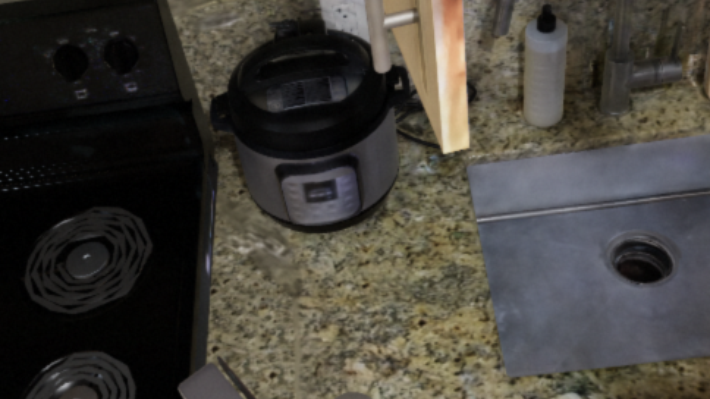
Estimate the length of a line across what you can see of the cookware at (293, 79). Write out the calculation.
Real size ≈ 18.6 cm
Edge pixels: (253, 49), (360, 130)
Size in the image = √((360 − 253)² + (130 − 49)²) = 134 px
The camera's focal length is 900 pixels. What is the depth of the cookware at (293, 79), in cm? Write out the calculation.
Distance from the camera = focal length × real size / size in the image = 900 × 18.6 / 134 = 124.9 cm
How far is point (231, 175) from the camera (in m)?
1.470
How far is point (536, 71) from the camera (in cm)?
136.2
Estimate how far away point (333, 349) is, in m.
1.212
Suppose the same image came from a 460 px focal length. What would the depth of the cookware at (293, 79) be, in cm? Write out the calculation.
Distance from the camera = focal length × real size / size in the image = 460 × 18.6 / 134 = 63.9 cm
